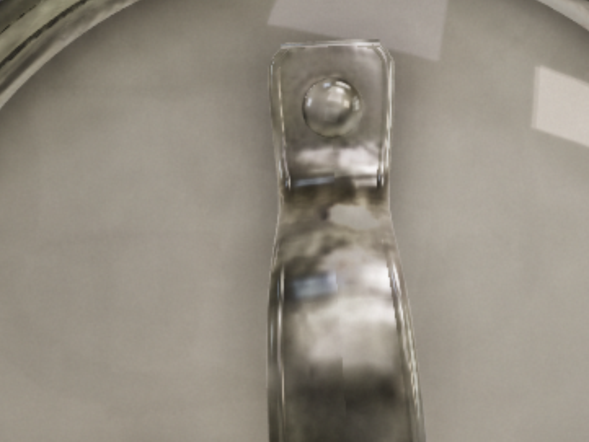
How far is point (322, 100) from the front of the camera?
82 mm

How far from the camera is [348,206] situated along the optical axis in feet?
0.253

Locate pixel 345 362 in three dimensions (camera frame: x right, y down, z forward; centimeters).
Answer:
(0.5, 1.4, 6.0)

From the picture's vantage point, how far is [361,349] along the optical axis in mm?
60

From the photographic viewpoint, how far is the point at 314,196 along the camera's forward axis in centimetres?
8.0

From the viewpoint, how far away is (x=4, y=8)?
92 millimetres

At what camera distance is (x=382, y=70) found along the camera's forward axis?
85 millimetres

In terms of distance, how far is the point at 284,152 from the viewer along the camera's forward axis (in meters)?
0.085

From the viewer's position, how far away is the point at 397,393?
0.193ft

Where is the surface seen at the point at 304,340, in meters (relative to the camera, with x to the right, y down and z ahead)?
(0.001, 0.012, 0.061)

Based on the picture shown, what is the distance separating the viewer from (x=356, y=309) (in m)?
0.062
